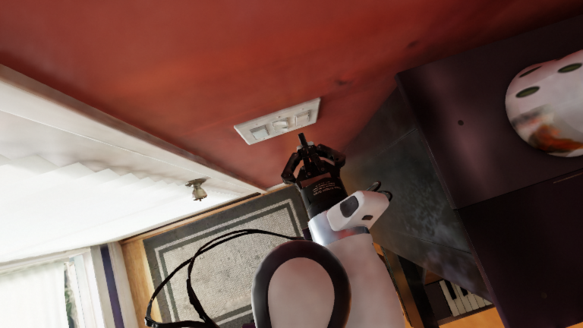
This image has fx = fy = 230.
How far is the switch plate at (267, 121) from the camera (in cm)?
46.8
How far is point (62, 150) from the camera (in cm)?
33.4
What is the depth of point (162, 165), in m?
0.523
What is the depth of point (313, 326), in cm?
20.4
